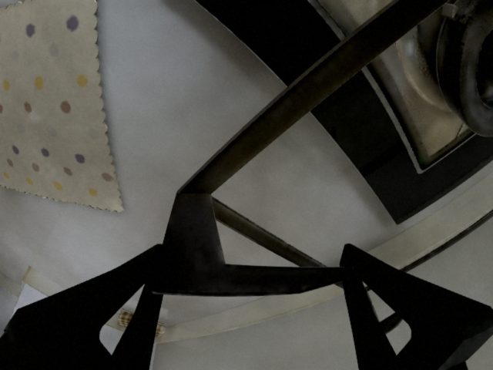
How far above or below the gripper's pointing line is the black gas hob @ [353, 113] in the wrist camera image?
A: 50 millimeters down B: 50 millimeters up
B
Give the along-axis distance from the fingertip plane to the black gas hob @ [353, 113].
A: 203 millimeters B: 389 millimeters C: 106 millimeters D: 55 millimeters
C
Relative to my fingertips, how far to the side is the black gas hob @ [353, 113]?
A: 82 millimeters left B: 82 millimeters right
B
